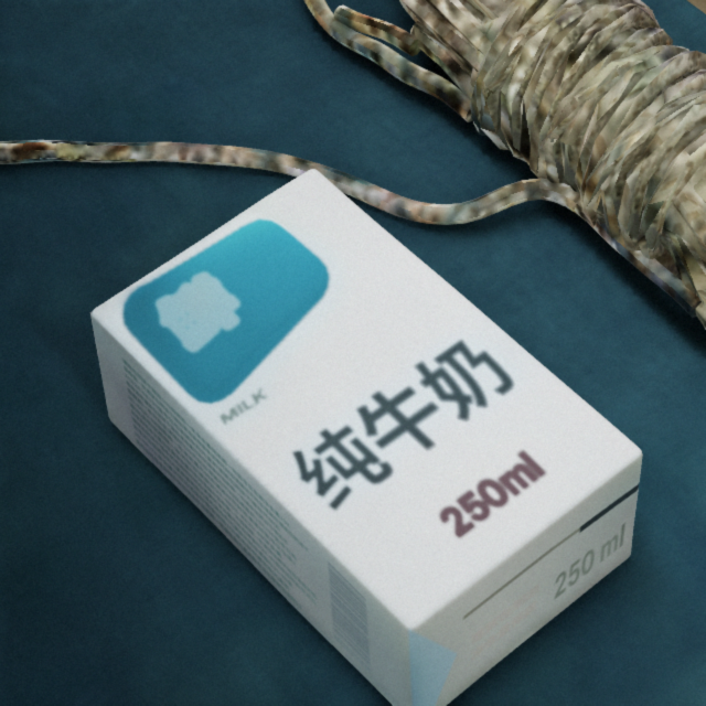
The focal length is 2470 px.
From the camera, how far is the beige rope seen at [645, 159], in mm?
562 mm
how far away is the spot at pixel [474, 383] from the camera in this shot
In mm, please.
521 mm
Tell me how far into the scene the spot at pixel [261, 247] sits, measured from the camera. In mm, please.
546 mm
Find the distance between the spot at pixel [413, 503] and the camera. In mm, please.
503 mm
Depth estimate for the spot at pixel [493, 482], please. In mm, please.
505 mm
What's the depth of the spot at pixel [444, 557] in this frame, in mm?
495 mm
